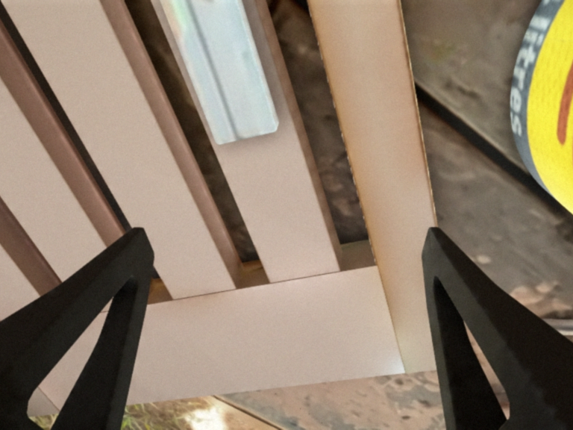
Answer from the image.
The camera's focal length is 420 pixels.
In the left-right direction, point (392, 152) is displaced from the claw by five centimetres right.
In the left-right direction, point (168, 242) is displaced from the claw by eight centimetres left.
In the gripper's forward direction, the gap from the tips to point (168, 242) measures seven centimetres.
